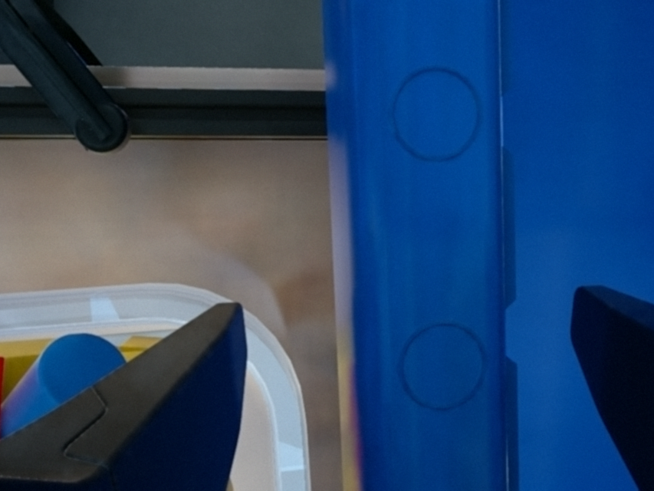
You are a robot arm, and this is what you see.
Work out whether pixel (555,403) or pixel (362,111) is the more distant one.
Pixel (555,403)
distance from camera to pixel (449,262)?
78 mm
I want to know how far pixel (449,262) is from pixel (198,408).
36 mm
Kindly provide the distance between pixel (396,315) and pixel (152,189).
234 mm
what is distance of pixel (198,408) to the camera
81 mm
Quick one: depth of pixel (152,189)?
292 mm
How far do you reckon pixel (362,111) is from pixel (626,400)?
56 mm
